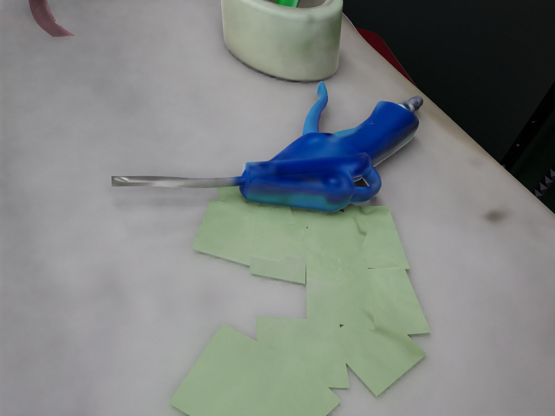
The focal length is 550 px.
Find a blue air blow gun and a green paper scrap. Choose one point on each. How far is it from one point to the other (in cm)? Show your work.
Blue air blow gun: pixel (350, 156), depth ≈ 36.7 cm
Green paper scrap: pixel (222, 233), depth ≈ 32.6 cm
Offset across the image ≈ 9.6 cm
Depth offset = 36.7 - 32.6 = 4.1 cm
Total distance = √(offset across the image² + depth offset²) = √(9.6² + 4.1²) = 10.4 cm
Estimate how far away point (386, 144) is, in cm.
39.9
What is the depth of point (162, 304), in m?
0.28
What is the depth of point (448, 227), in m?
0.38
